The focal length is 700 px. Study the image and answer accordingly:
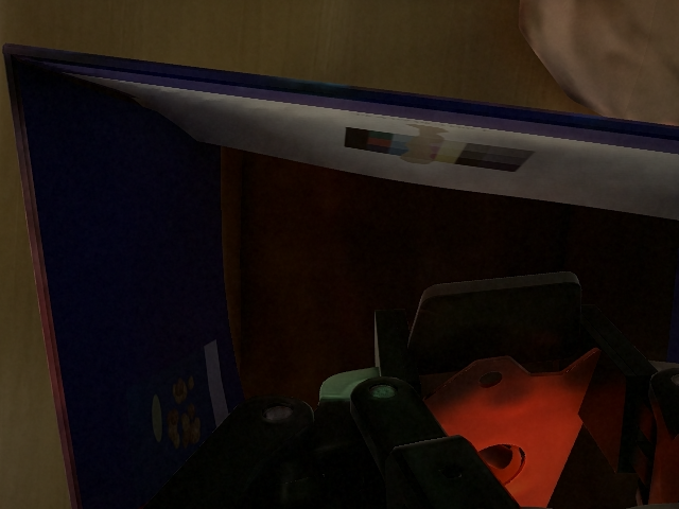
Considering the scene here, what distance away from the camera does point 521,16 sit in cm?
30.3

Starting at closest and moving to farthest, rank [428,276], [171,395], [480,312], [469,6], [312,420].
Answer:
[312,420], [480,312], [171,395], [469,6], [428,276]

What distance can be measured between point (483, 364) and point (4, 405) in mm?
319

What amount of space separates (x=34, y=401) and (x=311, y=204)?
0.601 feet

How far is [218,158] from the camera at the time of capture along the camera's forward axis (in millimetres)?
197

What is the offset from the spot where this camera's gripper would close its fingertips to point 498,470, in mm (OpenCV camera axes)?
(6, 34, 11)

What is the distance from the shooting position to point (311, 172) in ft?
1.13

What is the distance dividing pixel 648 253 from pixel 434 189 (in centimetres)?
12.2

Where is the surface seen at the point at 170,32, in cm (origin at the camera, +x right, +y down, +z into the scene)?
(-8.1, -10.7, 33.4)

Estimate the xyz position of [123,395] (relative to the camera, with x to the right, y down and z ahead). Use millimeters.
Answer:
(-46, 30, 148)

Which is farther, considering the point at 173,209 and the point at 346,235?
the point at 346,235

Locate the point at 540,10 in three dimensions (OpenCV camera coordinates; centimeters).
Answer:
(8.7, -10.5, 30.0)

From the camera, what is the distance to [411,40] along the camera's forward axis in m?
0.34

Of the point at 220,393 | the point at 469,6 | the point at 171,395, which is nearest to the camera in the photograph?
the point at 171,395

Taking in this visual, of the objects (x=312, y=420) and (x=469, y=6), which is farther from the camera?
(x=469, y=6)

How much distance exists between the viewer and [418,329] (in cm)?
13.8

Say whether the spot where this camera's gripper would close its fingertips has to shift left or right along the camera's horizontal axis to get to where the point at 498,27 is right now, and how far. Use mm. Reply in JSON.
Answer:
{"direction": "right", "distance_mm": 41}

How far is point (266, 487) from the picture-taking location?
117 mm

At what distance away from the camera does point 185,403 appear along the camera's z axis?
0.18 m

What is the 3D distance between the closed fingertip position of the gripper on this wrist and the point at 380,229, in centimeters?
18.5

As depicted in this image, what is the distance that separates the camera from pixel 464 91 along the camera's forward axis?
0.34 metres

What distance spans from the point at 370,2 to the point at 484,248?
0.13 meters

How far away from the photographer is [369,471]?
119 mm

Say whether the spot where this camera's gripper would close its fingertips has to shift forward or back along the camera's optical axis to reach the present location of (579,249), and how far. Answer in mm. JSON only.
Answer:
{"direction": "forward", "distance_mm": 163}

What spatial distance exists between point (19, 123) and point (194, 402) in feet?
0.30

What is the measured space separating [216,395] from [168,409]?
0.03 meters

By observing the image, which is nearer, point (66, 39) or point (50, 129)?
point (50, 129)
